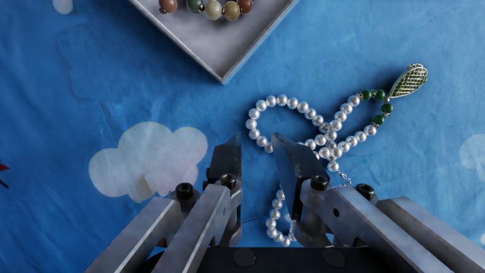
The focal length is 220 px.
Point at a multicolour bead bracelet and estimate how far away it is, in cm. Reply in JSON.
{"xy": [228, 8], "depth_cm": 12.8}
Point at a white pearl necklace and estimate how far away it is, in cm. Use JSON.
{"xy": [417, 70], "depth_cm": 14.6}
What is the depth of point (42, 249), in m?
0.174
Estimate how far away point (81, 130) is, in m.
0.159
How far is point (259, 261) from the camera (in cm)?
4.4
